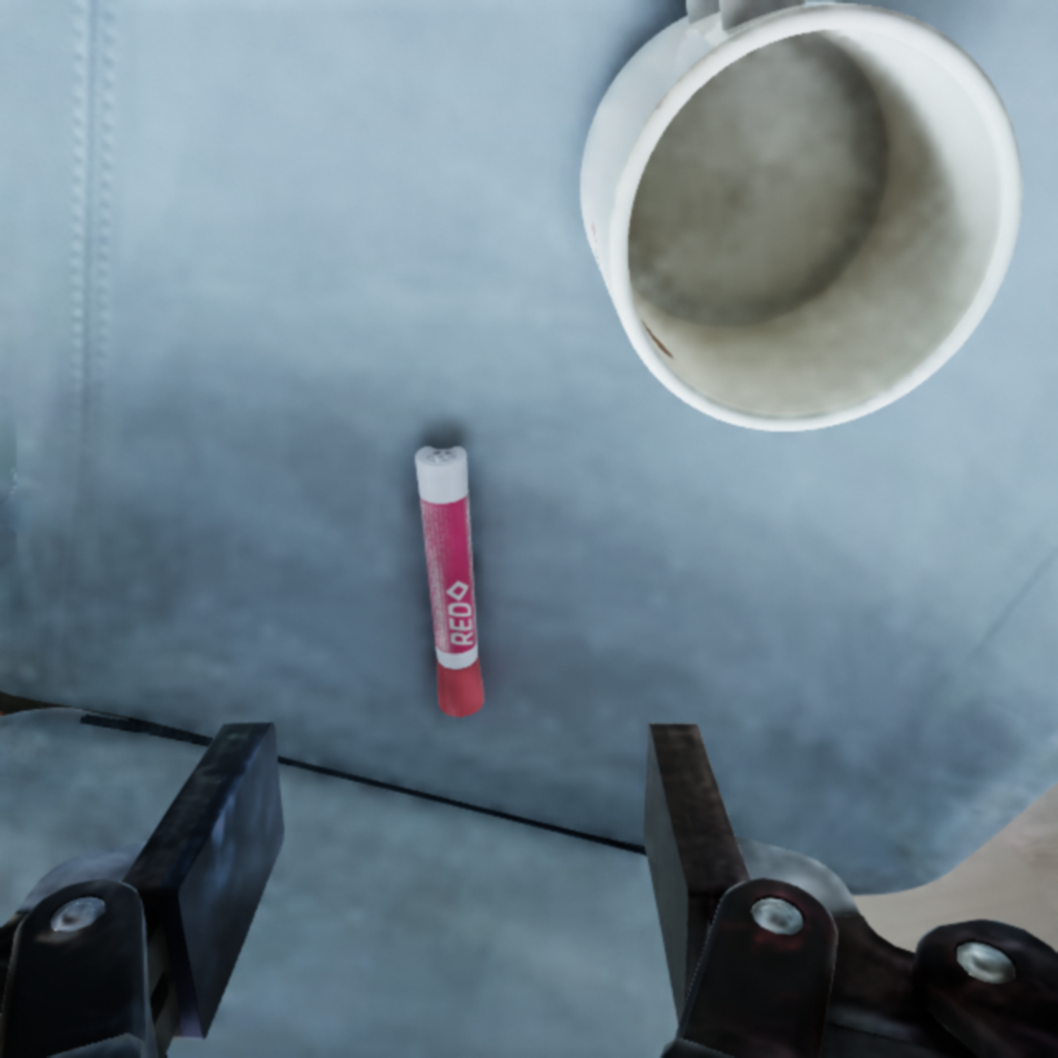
From the image, the width of the pink marker at [447, 523] is estimated at 0.7 inches.
Of the pink marker at [447, 523] and the white mug at [719, 156], the more remote from the camera is the pink marker.
The pink marker at [447, 523] and the white mug at [719, 156] sit about 6.0 inches from each other.
